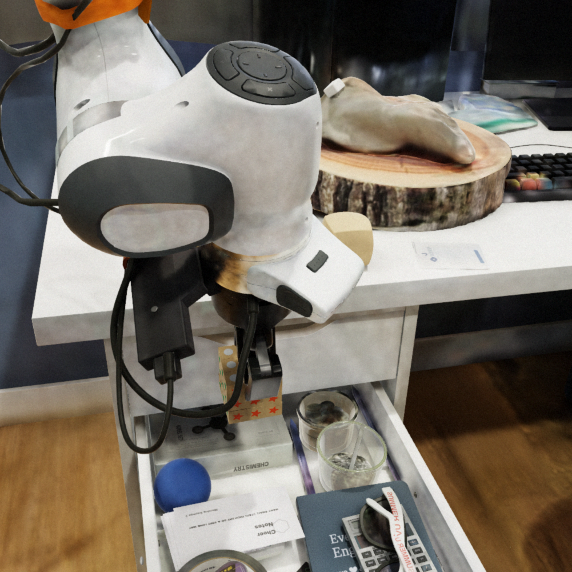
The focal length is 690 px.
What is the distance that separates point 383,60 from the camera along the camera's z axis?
1185 mm

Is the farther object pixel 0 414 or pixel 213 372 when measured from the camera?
pixel 0 414

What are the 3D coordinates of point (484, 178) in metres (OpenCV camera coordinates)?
(0.255, -0.139, 0.880)

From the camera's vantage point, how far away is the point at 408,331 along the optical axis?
828 millimetres

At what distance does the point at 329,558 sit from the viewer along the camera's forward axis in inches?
27.98

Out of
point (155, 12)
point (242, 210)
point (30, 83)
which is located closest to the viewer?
point (242, 210)

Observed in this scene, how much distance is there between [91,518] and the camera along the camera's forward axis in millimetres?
1412

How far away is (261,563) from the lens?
29.06 inches

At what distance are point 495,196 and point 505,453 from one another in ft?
2.861

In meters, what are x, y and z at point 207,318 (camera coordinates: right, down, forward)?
(-0.083, 0.034, 0.732)

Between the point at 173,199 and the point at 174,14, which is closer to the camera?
the point at 173,199

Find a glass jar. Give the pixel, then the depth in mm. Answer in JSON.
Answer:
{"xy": [336, 439], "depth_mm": 848}

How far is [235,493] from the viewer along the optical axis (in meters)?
0.821

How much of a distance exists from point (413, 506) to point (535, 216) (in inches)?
16.69

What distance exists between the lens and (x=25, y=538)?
1368mm

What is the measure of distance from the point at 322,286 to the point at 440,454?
1.183 meters

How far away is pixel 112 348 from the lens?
550 mm

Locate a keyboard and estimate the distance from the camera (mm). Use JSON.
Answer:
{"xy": [560, 183], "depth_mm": 961}

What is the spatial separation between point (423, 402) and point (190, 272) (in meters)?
1.304
